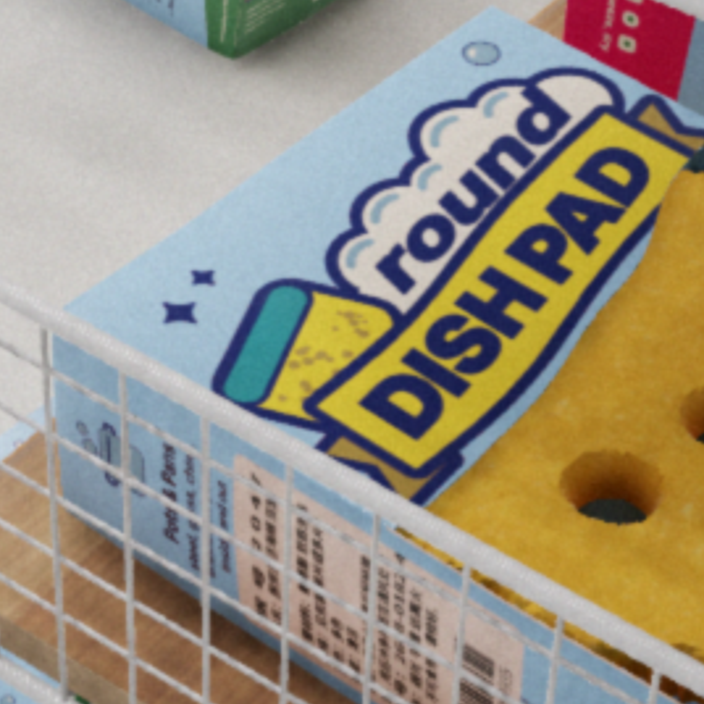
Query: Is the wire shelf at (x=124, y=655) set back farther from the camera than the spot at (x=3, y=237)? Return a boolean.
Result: false
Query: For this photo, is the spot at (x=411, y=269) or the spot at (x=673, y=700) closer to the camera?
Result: the spot at (x=673, y=700)
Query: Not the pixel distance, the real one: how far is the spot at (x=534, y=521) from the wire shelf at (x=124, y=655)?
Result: 6.0cm
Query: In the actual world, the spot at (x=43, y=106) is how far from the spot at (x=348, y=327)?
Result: 51.5cm
